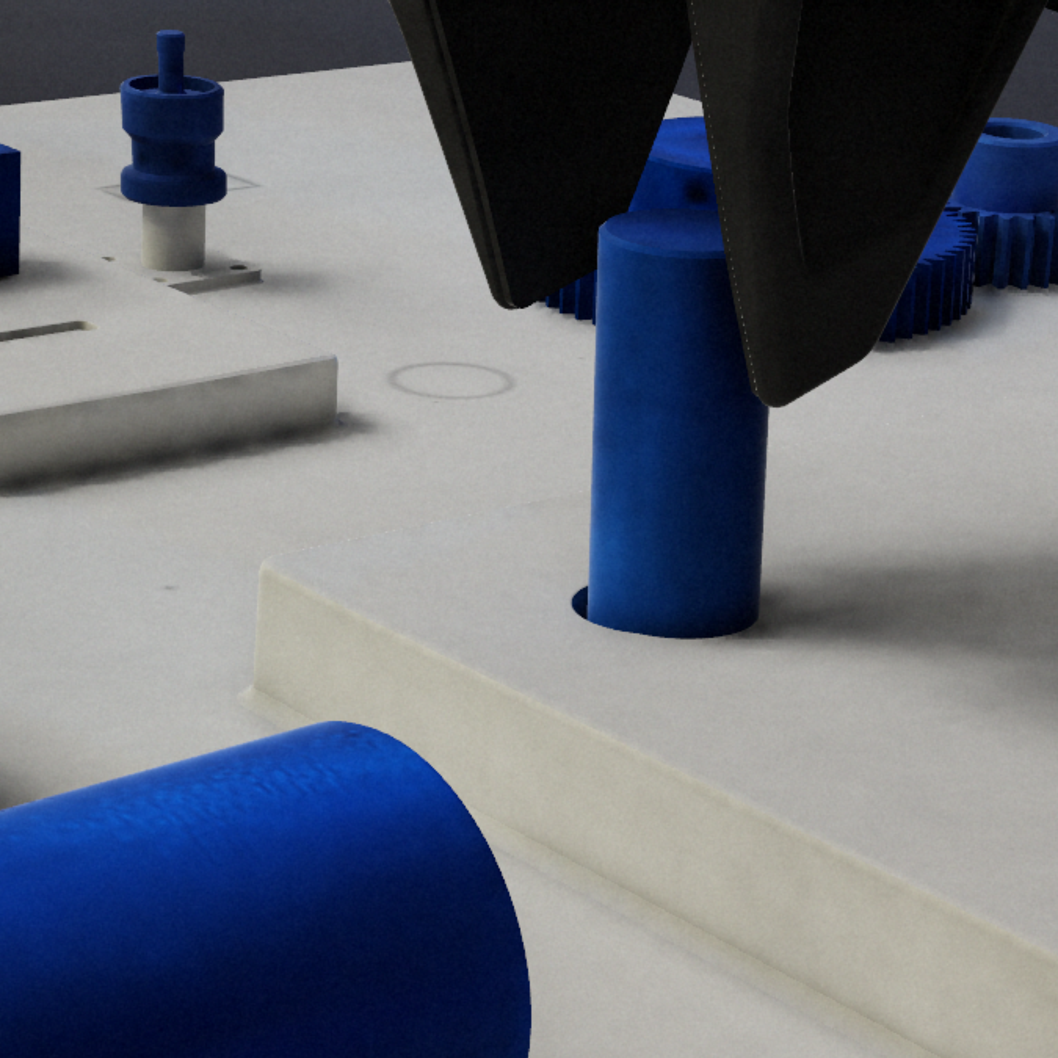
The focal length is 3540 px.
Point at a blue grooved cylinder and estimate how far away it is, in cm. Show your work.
Pixel: (177, 119)
Edge pixels: (173, 30), (173, 206)
Size in the image = 206 − 30 = 176 px
Physical size ≈ 2.3 cm
Depth = focal length × physical size / size in the image = 3540 × 2.3 / 176 = 46.3 cm
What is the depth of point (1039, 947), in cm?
26.0
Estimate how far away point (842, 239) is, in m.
0.294
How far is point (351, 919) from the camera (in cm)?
22.6
